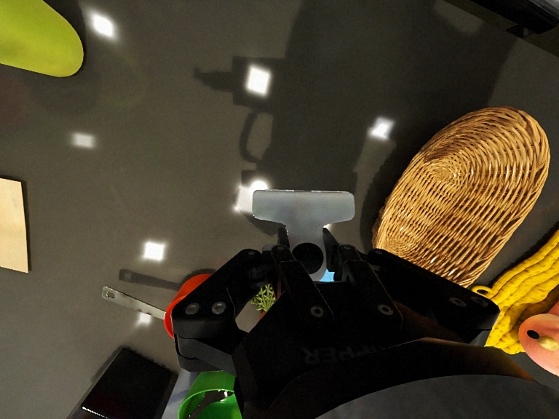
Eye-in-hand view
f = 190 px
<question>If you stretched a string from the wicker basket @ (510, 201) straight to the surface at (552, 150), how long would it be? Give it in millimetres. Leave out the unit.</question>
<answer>122</answer>
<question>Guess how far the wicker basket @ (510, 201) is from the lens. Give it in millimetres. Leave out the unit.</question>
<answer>235</answer>
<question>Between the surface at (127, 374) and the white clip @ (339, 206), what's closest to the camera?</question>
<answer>white clip @ (339, 206)</answer>
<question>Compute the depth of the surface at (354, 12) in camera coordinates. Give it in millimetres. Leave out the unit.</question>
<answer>206</answer>
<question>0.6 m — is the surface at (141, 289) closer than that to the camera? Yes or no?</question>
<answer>Yes</answer>
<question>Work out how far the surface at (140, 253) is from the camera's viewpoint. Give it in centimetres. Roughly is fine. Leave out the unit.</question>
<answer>27</answer>
